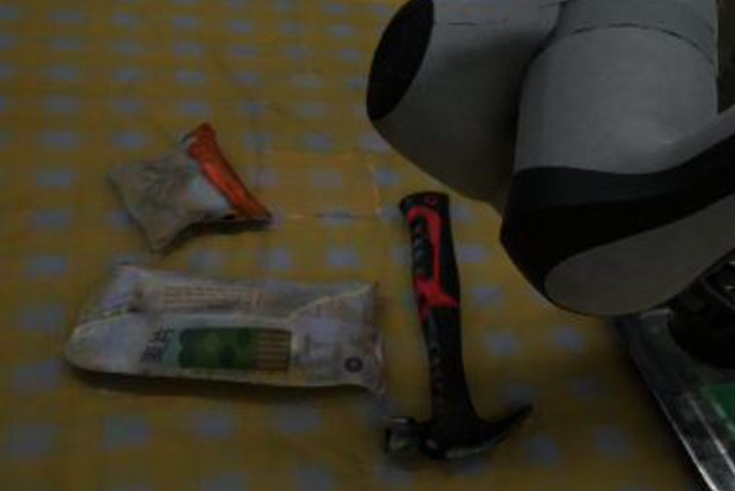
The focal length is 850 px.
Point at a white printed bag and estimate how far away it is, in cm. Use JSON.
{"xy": [176, 318], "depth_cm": 58.4}
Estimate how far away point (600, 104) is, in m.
0.37
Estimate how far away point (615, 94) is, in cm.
36.8
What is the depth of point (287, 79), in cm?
86.2
